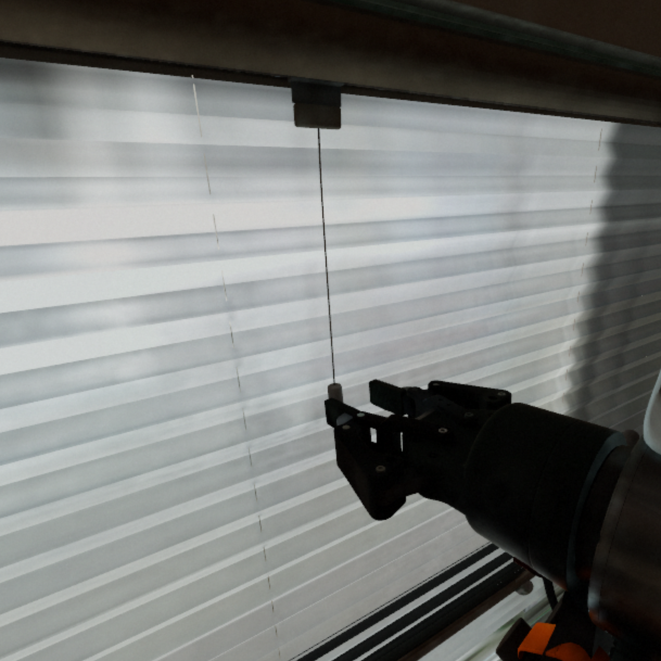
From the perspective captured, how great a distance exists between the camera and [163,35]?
0.537 feet

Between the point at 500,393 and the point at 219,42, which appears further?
the point at 500,393

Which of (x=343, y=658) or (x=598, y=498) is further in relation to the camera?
(x=343, y=658)

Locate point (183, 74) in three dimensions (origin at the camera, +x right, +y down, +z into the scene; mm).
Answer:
(-91, -158, 215)

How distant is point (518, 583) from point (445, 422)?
0.520 metres

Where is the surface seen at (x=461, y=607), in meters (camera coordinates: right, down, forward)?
(0.188, 0.399, 0.497)

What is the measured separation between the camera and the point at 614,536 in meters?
0.121

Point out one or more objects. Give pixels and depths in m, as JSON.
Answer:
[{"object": "window blind", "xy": [420, 634], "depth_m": 0.466}]

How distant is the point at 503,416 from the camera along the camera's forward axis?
0.578ft

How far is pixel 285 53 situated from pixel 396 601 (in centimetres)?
56.1

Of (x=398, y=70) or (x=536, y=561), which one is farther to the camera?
(x=398, y=70)

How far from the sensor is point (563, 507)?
0.454ft

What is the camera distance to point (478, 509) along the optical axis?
0.544 ft

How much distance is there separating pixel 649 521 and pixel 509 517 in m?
0.049

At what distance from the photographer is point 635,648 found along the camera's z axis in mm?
126

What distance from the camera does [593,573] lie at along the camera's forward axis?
12.5 centimetres

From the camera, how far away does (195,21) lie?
16.4 cm

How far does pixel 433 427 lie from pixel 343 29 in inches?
9.07
